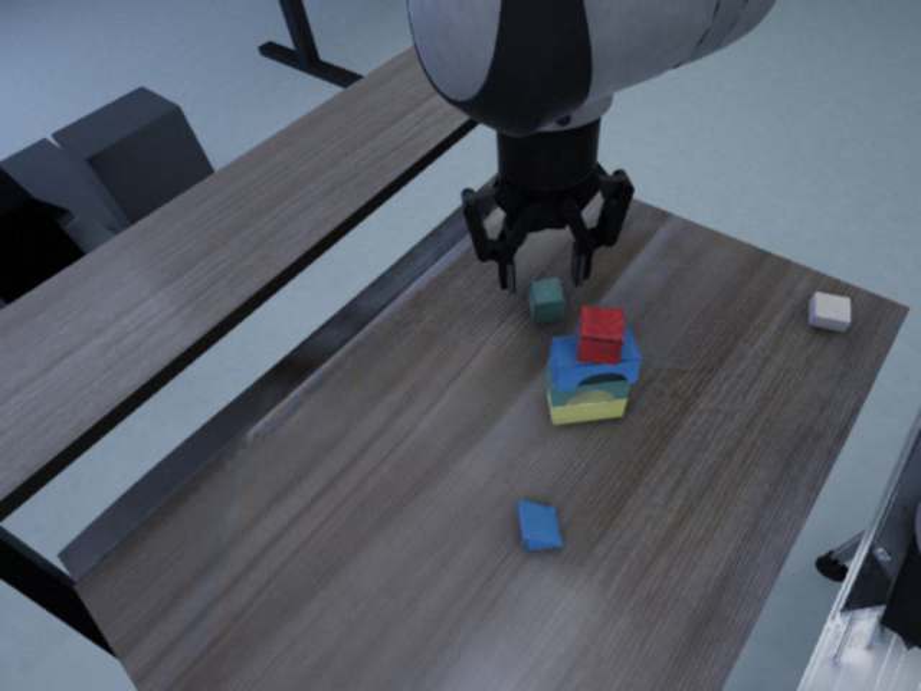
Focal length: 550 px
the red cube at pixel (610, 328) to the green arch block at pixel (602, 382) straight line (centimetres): 6.1
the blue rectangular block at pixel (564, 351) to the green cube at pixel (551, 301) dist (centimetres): 11.9
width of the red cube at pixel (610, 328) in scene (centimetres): 3.0
